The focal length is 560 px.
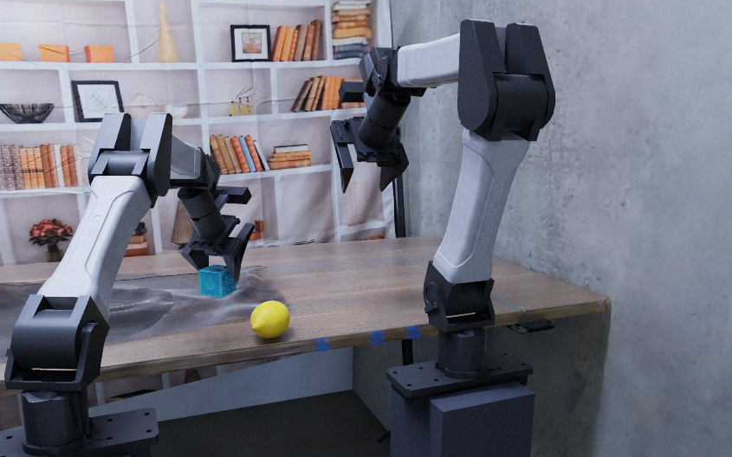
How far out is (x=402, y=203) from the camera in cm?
180.8

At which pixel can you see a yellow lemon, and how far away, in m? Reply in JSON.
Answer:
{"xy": [263, 316], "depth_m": 0.885}

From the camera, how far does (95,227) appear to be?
0.652 m

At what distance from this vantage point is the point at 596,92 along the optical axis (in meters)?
1.185

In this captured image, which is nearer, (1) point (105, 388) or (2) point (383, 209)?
(1) point (105, 388)

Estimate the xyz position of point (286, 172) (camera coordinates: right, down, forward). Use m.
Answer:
(-0.233, -0.162, 1.627)

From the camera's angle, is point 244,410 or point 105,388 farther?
point 244,410

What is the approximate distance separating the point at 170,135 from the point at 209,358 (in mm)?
343

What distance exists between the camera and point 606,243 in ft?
3.852

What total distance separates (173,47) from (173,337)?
0.858 meters

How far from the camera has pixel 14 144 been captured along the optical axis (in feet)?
4.292

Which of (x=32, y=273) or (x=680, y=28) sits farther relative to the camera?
(x=32, y=273)

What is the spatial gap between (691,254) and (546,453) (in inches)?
25.12

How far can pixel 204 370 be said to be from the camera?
5.294 feet

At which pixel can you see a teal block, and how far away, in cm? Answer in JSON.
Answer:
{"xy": [213, 286], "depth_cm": 111.7}

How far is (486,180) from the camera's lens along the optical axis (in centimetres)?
66.7

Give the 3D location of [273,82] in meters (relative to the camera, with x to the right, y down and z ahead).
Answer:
(-0.261, -0.410, 1.576)

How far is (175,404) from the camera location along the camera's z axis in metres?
2.316

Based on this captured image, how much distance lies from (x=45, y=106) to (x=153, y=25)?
335mm
